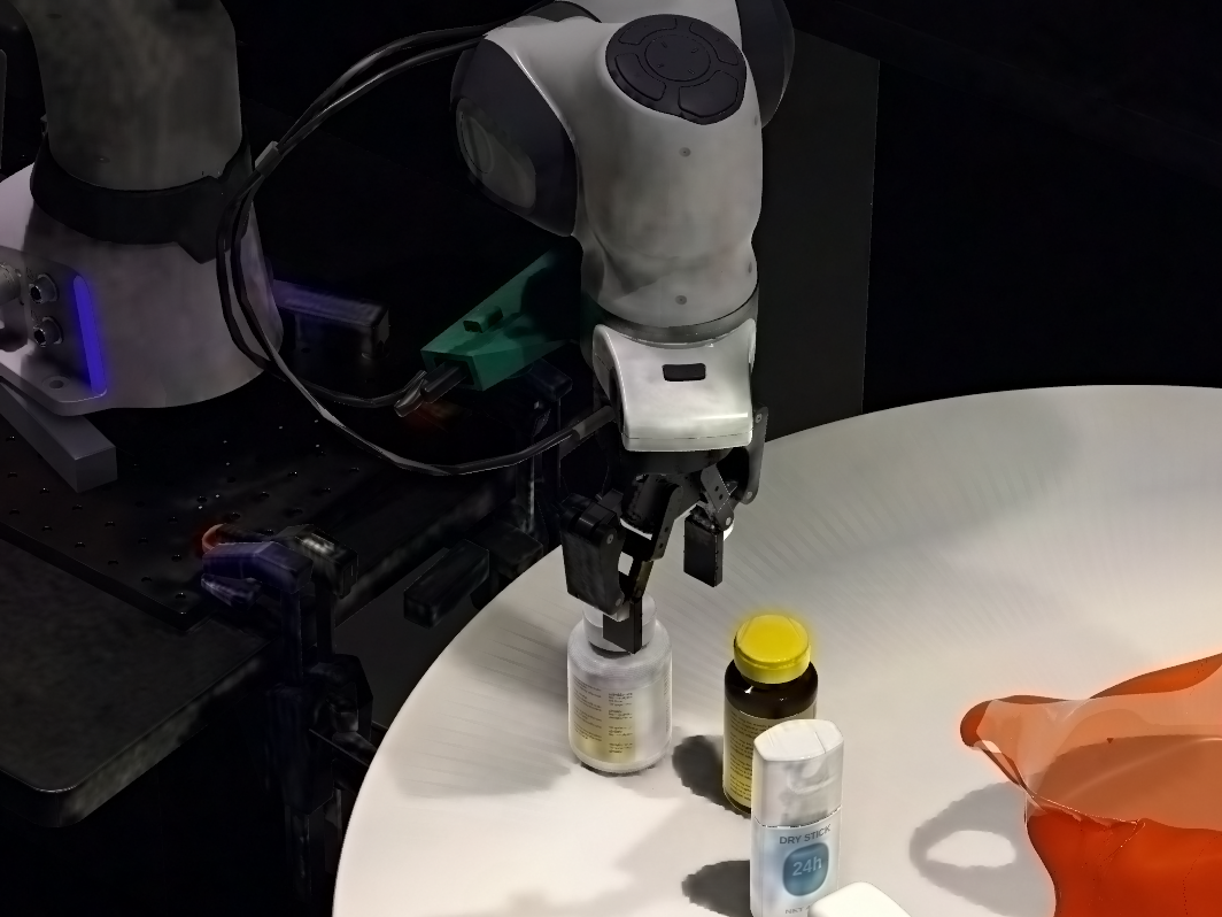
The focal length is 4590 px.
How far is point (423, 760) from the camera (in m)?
2.50
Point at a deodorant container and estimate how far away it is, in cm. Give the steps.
Location: (793, 864)
Opposite edges: (750, 866), (839, 866)
Size in the image = 839 - 750 = 89 px
True size ≈ 4.8 cm
Depth = focal length * true size / size in the image = 4590 * 4.8 / 89 = 247.6 cm
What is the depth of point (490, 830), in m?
2.46
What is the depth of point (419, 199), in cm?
293.4
